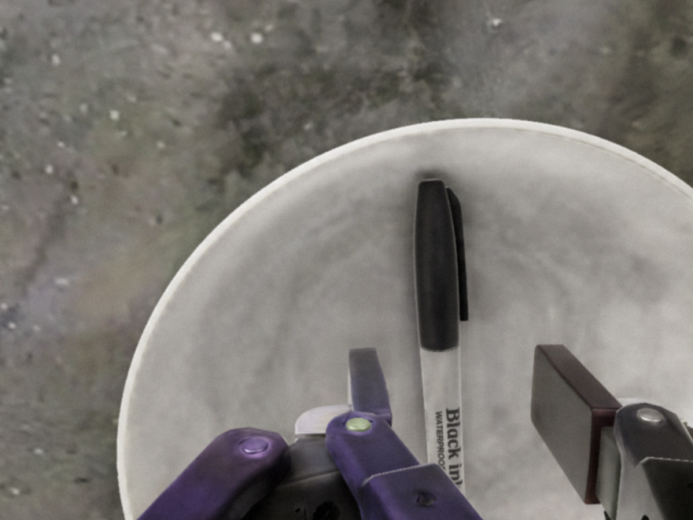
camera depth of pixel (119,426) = 15.8 centimetres
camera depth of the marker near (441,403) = 20.2 centimetres
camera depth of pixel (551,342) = 22.8 centimetres
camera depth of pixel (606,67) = 21.1 centimetres
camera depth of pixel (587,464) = 13.5 centimetres
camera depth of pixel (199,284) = 16.8 centimetres
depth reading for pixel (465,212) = 21.1 centimetres
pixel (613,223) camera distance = 19.3 centimetres
